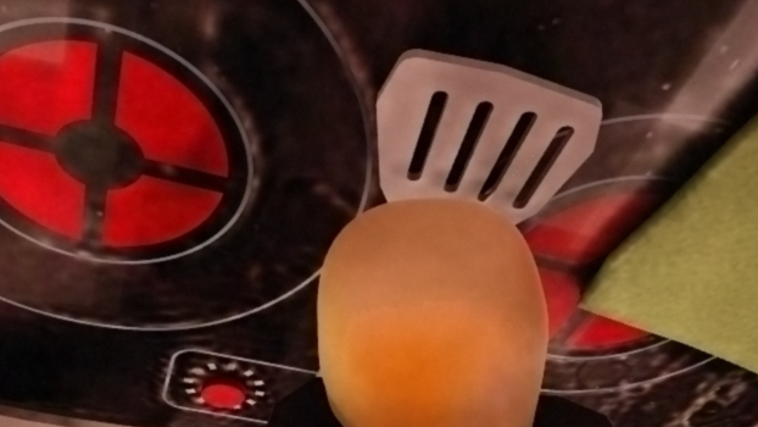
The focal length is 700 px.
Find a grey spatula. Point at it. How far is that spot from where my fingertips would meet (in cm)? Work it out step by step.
Where the fingertips would meet: at (427, 409), depth: about 11.5 cm
Grey spatula: at (403, 123), depth: about 12.0 cm
Ahead = object depth - fingertip depth = 12.0 - 11.5 = 0.5 cm
Right of the fingertips: about -0.4 cm
Down from the fingertips: about -4.7 cm
Distance = sqrt(ahead^2 + right^2 + down^2) = sqrt(0.5^2 + (-0.4)^2 + (-4.7)^2) = 4.7 cm
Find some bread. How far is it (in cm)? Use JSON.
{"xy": [402, 298], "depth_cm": 7.7}
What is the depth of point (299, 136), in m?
0.135
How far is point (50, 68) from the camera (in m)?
0.124
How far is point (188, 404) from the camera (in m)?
0.198
